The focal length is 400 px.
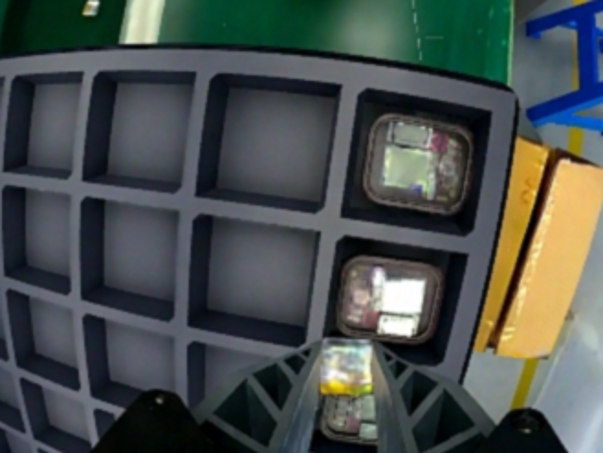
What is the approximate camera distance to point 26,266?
0.618ft

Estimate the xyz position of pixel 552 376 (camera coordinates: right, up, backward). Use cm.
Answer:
(83.2, -50.4, -109.9)

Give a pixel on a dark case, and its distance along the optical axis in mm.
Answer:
[371, 309], 162 mm

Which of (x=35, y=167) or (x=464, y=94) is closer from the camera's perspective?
(x=464, y=94)

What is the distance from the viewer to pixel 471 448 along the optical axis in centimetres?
5.9

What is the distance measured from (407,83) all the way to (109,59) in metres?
0.123

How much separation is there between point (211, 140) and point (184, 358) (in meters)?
0.093

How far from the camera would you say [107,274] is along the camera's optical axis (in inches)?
7.19

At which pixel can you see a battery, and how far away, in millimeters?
(356,354), 115 millimeters

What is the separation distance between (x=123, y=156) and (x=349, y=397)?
0.149 metres

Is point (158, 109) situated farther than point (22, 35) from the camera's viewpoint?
No

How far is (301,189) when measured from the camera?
164 mm

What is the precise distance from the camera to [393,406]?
0.070 m

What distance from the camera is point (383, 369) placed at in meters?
0.089

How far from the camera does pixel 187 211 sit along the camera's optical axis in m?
0.155

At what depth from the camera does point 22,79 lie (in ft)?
0.538

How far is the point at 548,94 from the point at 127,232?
119.6 centimetres

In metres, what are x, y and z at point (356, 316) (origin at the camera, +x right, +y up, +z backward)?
(0.022, -0.037, -0.162)

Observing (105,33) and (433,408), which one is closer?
(433,408)
